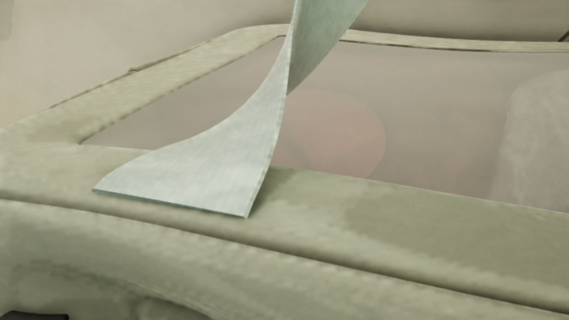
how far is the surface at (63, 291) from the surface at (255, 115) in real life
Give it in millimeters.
Just about 37 mm.
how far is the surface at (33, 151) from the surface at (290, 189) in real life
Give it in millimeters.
Just about 48 mm.
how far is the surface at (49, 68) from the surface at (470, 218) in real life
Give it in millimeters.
Just about 246 mm.
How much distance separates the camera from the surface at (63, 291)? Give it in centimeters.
Roughly 7.2 cm from the viewpoint.
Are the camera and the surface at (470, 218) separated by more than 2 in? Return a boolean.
true
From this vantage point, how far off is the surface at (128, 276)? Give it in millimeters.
The camera is 63 mm from the surface at (128, 276).
